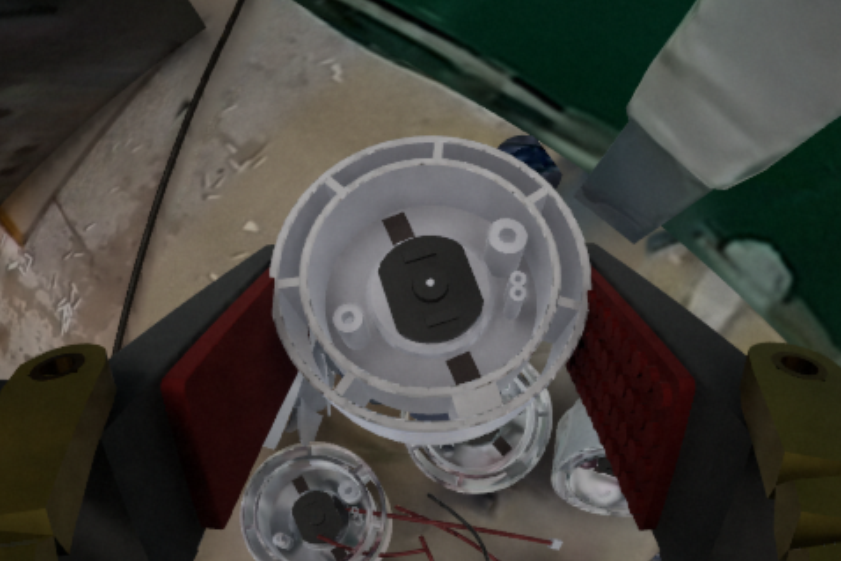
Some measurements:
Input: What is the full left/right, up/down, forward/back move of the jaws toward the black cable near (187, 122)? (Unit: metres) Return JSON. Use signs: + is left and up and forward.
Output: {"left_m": 0.12, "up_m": 0.04, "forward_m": 0.14}
